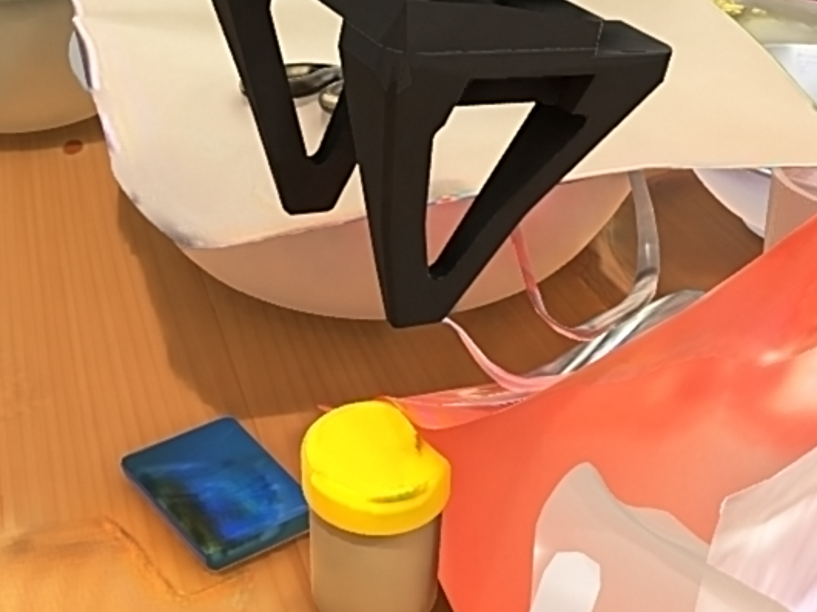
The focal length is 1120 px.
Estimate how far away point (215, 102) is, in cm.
41.2
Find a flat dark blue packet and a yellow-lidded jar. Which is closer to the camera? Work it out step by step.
Flat dark blue packet: at (242, 484), depth ≈ 39.0 cm
Yellow-lidded jar: at (379, 475), depth ≈ 31.8 cm
Comparison: 31.8 < 39.0
Answer: yellow-lidded jar
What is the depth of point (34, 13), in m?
0.573
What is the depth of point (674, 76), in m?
0.438
